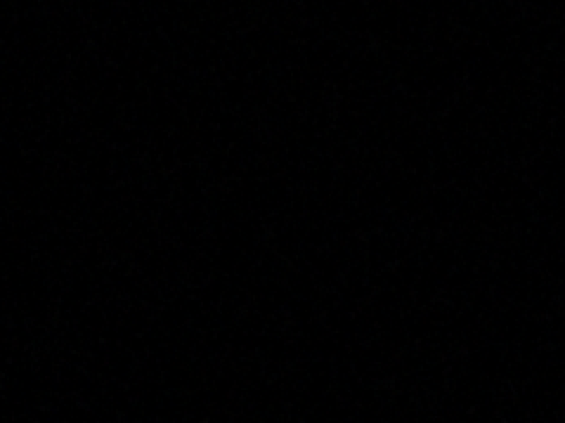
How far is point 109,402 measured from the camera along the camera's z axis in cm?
406.5

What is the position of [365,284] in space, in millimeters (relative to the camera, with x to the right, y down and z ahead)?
(56, 50, 3986)

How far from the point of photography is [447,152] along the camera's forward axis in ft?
12.880

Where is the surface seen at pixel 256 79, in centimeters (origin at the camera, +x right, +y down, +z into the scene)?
(-1.7, -8.8, 392.3)

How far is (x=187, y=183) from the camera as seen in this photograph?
13.027 feet

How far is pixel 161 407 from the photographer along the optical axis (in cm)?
406.0

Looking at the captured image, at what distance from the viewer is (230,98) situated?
3.933 metres

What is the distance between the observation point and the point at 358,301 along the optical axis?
3993 mm

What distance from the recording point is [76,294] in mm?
4027

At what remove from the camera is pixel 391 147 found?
3931mm

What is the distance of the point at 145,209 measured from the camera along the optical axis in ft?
13.077
